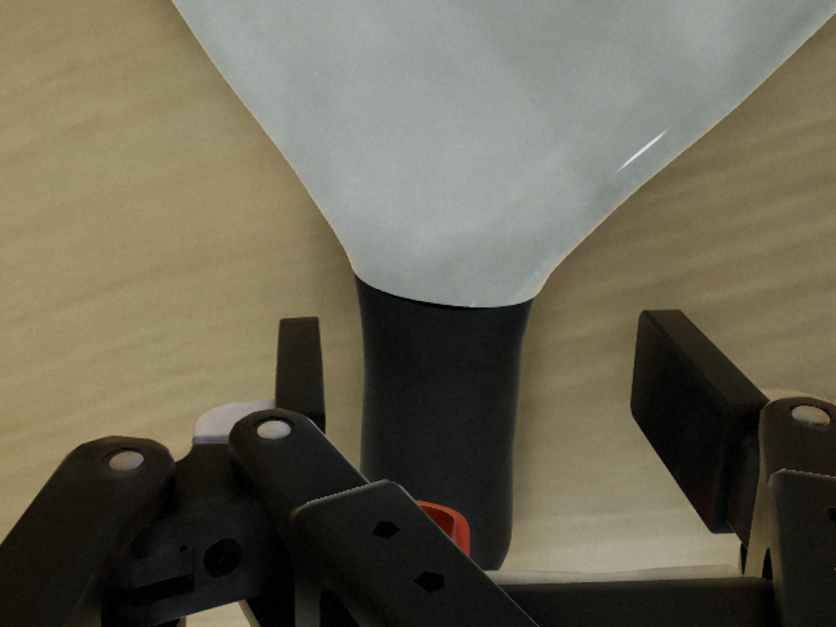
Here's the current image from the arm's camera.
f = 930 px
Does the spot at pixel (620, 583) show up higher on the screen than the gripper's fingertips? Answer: no
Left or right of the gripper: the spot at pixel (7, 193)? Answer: left
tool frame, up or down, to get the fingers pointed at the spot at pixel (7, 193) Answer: up
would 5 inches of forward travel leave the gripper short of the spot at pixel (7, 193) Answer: no
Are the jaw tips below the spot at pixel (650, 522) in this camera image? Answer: no
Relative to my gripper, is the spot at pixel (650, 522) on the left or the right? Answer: right
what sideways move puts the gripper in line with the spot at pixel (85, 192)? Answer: 3.3 inches to the left
